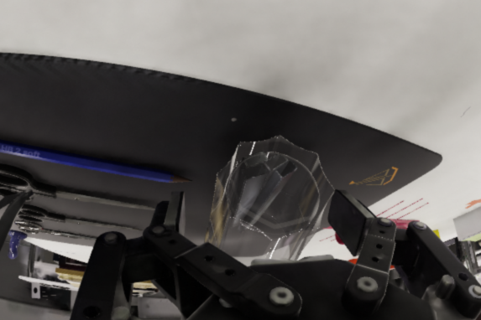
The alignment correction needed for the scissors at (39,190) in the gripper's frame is 162 millimetres left and 12 millimetres down.
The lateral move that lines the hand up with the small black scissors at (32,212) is 213 millimetres left.
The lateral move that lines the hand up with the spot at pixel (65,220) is 179 millimetres left.
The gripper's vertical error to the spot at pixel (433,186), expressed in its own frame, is 26 millimetres down.
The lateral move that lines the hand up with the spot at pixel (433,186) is 220 millimetres right.
